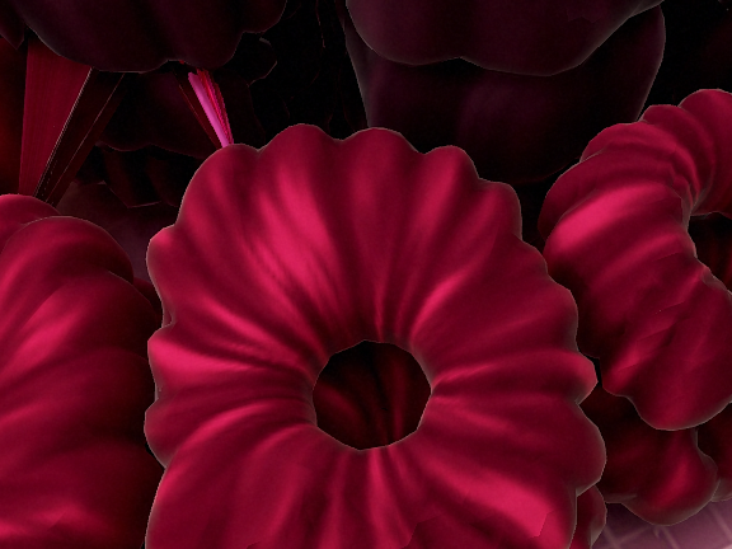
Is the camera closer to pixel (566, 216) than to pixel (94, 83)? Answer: yes
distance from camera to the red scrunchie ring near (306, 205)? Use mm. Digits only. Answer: 123
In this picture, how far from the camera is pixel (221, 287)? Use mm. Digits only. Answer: 118
